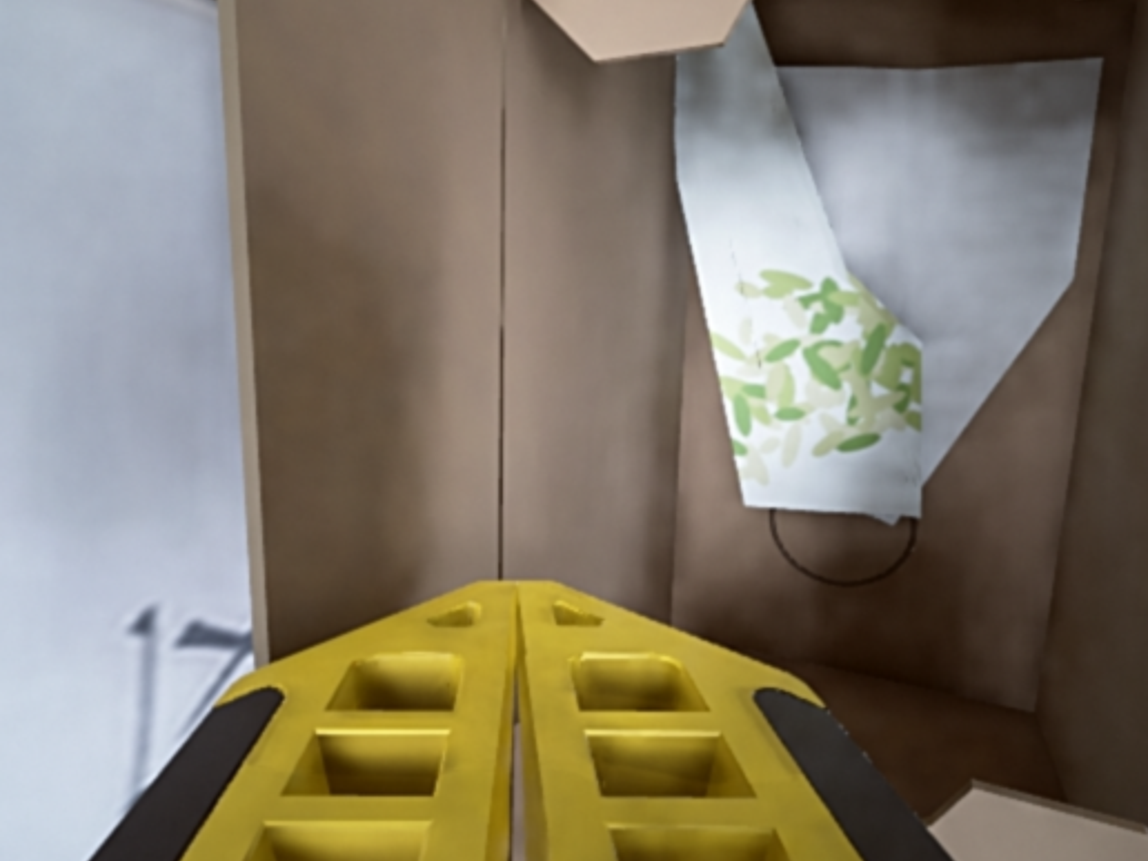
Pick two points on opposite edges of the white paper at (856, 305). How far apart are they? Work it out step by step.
Real span ≈ 12.4 cm
Edges: (829, 511), (888, 69)
Span in pixels = √((888 − 829)² + (511 − 69)²) = 446 px
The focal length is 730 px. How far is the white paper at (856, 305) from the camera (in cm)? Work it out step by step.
Depth = focal length × real span / span in pixels = 730 × 12.4 / 446 = 20.3 cm
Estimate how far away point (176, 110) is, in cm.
12.6
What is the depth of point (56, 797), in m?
0.148
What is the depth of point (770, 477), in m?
0.214
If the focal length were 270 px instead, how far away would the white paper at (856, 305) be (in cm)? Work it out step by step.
Depth = focal length × real span / span in pixels = 270 × 12.4 / 446 = 7.5 cm
